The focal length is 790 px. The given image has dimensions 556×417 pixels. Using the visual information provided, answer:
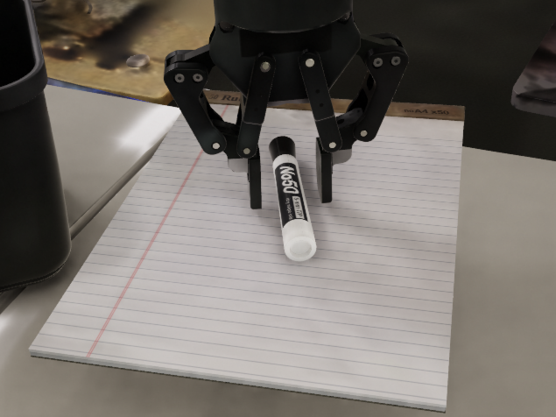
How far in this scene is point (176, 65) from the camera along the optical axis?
437 millimetres

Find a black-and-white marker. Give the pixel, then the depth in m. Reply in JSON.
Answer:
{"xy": [299, 218], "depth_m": 0.466}

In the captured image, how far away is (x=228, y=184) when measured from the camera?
20.93 inches

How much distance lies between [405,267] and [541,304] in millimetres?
159

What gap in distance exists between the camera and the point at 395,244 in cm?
47.1

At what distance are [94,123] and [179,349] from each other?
448 millimetres

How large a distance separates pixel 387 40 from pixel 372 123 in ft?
0.159

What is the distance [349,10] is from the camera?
0.423m

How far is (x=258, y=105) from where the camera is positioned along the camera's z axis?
0.447 meters

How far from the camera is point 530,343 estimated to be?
1.737 ft

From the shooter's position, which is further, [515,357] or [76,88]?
[76,88]

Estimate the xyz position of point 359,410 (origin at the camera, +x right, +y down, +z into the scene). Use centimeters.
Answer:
(5.1, 12.5, 49.0)

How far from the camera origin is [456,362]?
1.702ft

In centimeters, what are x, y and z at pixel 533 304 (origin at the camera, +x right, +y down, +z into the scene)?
(18.2, 6.8, 56.1)

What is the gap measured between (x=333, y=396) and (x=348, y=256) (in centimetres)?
10.3

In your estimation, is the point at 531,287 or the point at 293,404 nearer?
the point at 293,404

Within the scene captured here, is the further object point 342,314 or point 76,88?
point 76,88

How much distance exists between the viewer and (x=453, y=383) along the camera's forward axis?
0.505 meters
